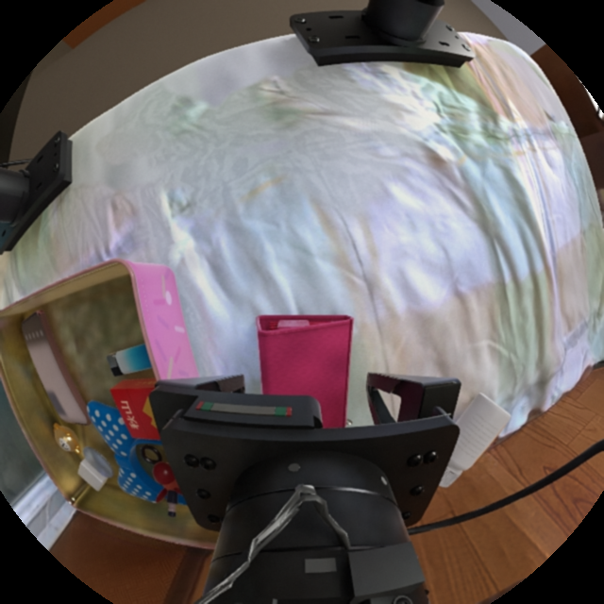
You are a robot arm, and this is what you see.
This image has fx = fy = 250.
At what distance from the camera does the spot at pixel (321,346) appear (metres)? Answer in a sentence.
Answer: The range from the camera to the spot at pixel (321,346) is 0.158 metres.
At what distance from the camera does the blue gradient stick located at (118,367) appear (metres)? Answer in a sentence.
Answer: The range from the camera to the blue gradient stick located at (118,367) is 0.176 metres.
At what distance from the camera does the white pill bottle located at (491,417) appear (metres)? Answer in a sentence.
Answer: The range from the camera to the white pill bottle located at (491,417) is 0.163 metres.
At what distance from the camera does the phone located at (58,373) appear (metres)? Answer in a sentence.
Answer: The range from the camera to the phone located at (58,373) is 0.176 metres.
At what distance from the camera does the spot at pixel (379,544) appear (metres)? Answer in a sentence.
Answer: The range from the camera to the spot at pixel (379,544) is 0.032 metres.
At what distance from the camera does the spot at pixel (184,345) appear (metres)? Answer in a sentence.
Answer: The range from the camera to the spot at pixel (184,345) is 0.174 metres.
